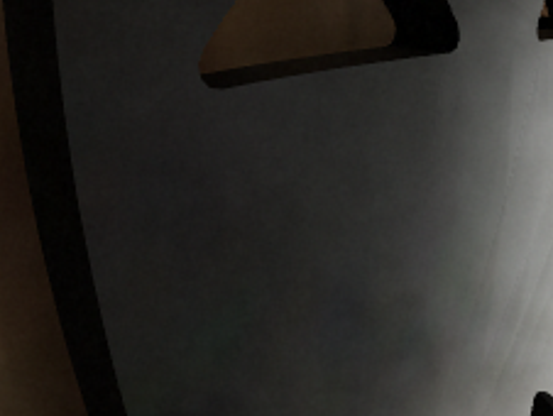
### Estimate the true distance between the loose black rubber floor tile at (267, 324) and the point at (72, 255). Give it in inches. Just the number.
1.5

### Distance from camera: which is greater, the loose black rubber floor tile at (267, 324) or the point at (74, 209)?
loose black rubber floor tile at (267, 324)

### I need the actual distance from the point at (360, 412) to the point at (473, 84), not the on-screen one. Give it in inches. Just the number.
3.2

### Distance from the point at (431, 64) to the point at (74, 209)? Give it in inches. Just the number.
3.1

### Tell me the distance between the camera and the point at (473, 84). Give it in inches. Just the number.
5.4

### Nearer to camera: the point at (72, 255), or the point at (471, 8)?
point at (72, 255)

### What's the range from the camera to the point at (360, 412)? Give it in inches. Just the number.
5.4

